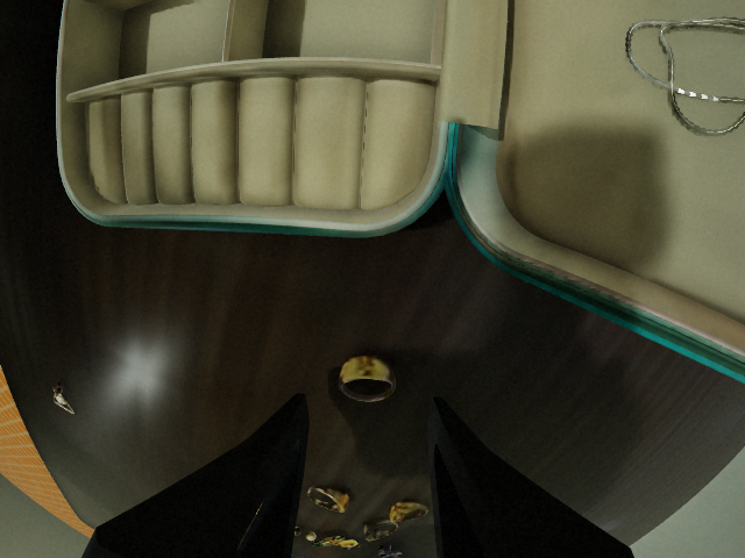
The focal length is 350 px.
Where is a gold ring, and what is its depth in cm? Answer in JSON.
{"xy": [385, 373], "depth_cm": 11.0}
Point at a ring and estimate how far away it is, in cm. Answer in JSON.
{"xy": [371, 527], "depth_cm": 16.3}
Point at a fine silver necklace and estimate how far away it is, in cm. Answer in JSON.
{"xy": [723, 131], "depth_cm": 3.2}
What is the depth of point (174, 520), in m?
0.040
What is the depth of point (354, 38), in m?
0.072
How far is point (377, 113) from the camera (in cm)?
6.5
